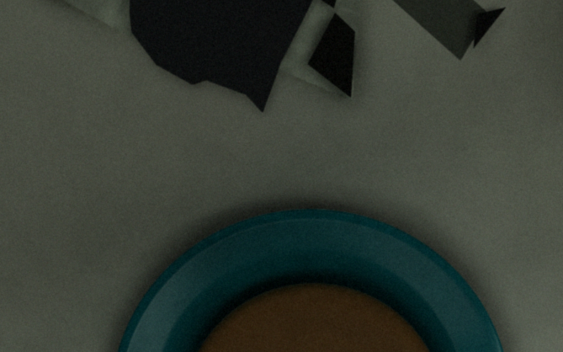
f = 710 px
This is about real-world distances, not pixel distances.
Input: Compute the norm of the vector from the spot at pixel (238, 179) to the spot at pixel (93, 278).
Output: 46mm.
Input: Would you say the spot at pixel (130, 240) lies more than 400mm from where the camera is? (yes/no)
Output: No.
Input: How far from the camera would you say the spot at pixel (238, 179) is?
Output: 185mm.
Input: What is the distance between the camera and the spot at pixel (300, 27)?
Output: 182mm.
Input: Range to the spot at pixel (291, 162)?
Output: 184mm.
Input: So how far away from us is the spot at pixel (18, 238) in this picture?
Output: 190mm.
